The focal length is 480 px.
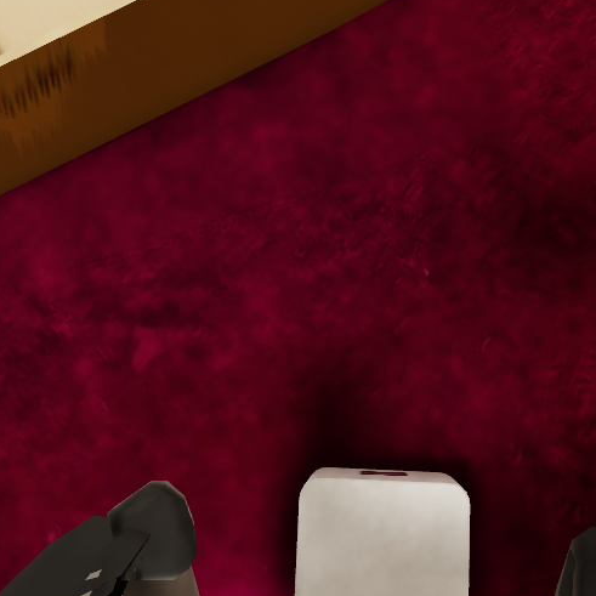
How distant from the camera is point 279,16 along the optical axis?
0.510 feet

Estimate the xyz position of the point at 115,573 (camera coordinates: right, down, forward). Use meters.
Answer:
(-0.023, 0.036, 0.061)

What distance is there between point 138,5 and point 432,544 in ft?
0.503

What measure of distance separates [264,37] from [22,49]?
65 mm

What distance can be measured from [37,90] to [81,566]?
127 mm

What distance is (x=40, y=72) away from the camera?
5.53 inches

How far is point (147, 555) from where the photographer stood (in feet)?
0.207

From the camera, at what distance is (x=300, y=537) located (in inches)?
4.56

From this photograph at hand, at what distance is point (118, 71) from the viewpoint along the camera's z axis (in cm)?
15.0

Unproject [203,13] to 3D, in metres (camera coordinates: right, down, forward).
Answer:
(-0.023, -0.075, 0.144)

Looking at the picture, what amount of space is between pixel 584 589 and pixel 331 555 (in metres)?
0.061

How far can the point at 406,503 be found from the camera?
0.373 feet

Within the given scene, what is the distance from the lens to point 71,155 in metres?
0.171

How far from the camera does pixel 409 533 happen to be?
0.112 metres
